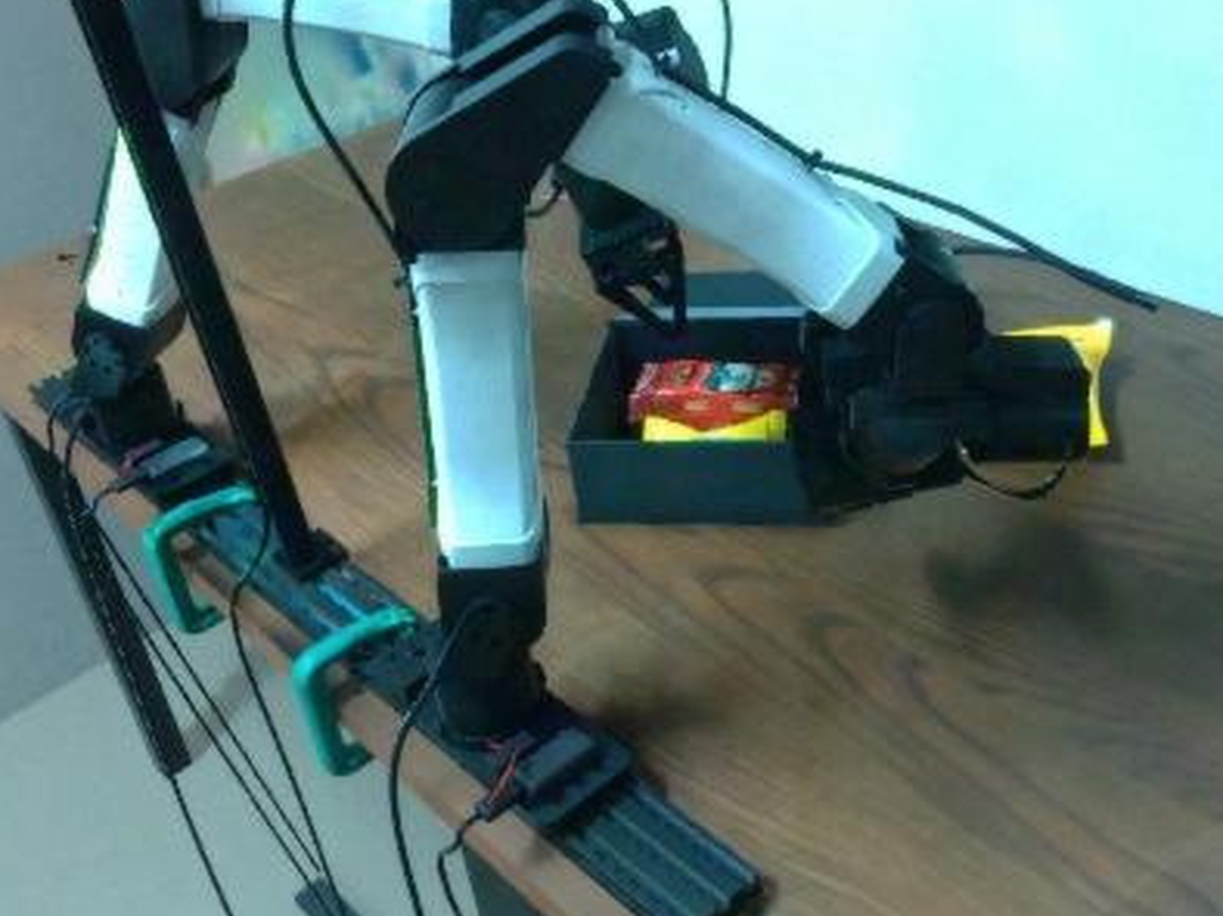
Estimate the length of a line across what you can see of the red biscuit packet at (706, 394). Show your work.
Actual size ≈ 15.0 cm
Edge pixels: (630, 401), (809, 386)
Size in the image = sqrt((809 - 630)^2 + (401 - 386)^2) = 180 px
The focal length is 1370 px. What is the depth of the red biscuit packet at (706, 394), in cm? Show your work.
Depth = focal length * actual size / size in the image = 1370 * 15.0 / 180 = 114.2 cm
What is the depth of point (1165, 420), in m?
1.131
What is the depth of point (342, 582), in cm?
101.1
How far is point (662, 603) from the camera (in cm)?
99.1
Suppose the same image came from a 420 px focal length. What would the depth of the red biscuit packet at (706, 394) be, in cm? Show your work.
Depth = focal length * actual size / size in the image = 420 * 15.0 / 180 = 35.0 cm
